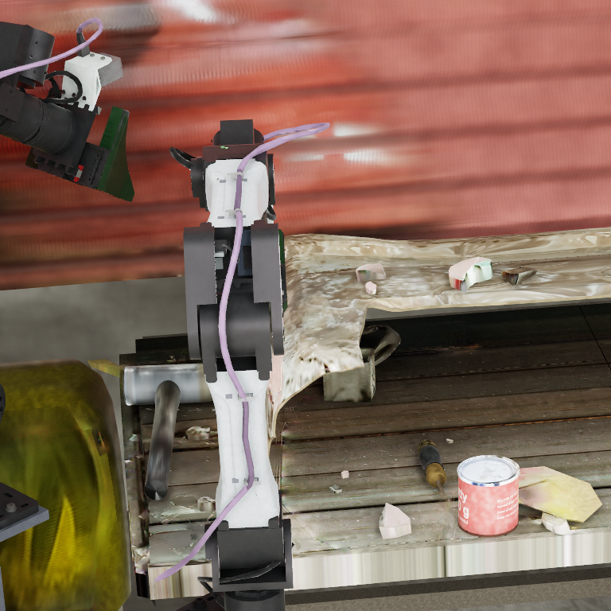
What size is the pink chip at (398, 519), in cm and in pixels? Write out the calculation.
Physical span ≈ 3.6 cm
Opposite edges: (379, 521), (409, 518)
Span in pixels = √((409 − 379)² + (521 − 518)²) = 30 px
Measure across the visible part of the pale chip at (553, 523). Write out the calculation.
Physical span ≈ 3.3 cm
Opposite edges: (541, 520), (569, 528)
Span in pixels = √((569 − 541)² + (528 − 520)²) = 29 px
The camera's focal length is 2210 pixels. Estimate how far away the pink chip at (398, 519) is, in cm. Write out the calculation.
Depth = focal length × physical span / span in pixels = 2210 × 3.6 / 30 = 265.2 cm
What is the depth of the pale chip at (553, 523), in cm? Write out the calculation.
Depth = focal length × physical span / span in pixels = 2210 × 3.3 / 29 = 251.5 cm
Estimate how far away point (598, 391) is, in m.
2.842
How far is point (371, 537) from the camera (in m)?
2.521
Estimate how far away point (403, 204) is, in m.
2.928
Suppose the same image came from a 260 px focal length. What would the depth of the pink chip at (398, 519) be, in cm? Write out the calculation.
Depth = focal length × physical span / span in pixels = 260 × 3.6 / 30 = 31.2 cm
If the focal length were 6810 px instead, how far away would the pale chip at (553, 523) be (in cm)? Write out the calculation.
Depth = focal length × physical span / span in pixels = 6810 × 3.3 / 29 = 774.9 cm
